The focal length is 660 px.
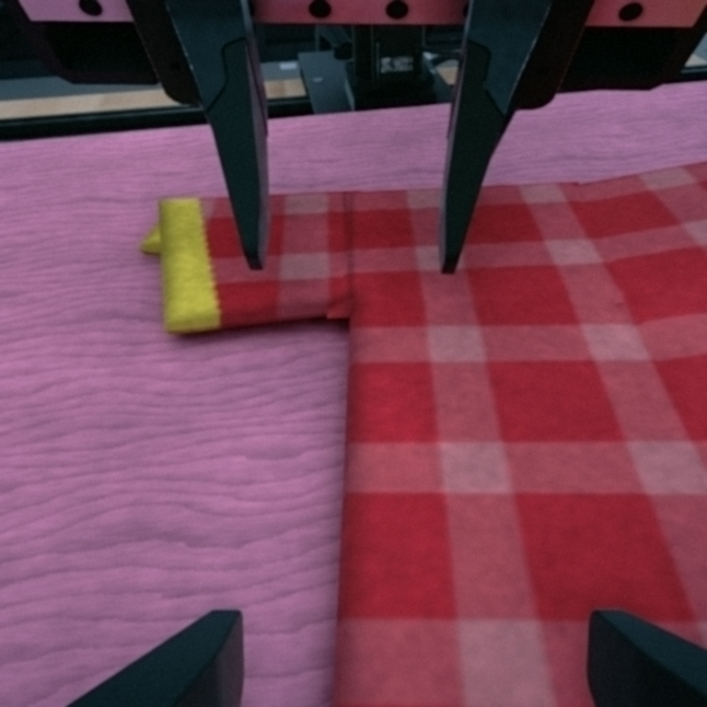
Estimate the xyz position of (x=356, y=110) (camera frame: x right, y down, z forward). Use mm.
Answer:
(3, -193, 521)

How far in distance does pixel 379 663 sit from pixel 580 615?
0.114ft

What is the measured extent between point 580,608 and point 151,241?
0.564ft

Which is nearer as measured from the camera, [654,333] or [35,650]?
[35,650]

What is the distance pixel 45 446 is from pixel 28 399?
0.76 inches

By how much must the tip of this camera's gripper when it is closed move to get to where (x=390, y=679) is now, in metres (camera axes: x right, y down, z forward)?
(-0.002, 0.014, 0.023)

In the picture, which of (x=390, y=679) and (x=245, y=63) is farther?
(x=245, y=63)

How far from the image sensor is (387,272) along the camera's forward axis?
19.1cm

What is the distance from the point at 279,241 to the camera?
208 millimetres

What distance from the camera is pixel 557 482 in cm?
13.2

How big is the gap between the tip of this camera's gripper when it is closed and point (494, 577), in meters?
0.039

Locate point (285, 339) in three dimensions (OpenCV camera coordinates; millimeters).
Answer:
(-19, -4, 184)

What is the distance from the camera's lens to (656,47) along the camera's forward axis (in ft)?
0.633

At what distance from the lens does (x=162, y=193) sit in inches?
10.11

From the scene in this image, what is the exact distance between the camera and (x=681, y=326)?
0.536ft

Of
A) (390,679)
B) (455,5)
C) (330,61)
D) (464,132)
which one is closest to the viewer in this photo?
(390,679)

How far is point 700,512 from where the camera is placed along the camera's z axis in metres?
0.125

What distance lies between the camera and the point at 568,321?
0.171 meters

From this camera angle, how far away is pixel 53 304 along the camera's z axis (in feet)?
0.659

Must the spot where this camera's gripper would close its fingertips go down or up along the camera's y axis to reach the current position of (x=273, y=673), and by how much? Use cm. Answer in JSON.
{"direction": "down", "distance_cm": 1.8}

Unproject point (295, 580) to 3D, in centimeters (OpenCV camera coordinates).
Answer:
(-1.1, 4.4, 12.7)

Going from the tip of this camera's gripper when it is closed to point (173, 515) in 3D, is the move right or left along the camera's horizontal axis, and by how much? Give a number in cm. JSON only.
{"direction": "left", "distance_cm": 4.6}

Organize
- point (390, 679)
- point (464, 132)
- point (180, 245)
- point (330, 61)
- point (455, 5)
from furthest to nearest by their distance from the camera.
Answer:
point (330, 61) > point (180, 245) > point (455, 5) > point (464, 132) > point (390, 679)

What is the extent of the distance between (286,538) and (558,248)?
0.395 feet

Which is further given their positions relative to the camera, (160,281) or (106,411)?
(160,281)

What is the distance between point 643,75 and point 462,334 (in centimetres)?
9.9

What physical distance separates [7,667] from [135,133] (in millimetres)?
251
